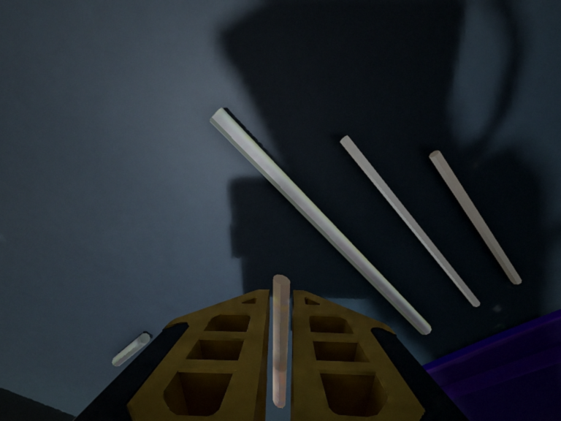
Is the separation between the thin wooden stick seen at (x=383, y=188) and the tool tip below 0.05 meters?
No.
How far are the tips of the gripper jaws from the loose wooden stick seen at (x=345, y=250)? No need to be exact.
0.04 meters.
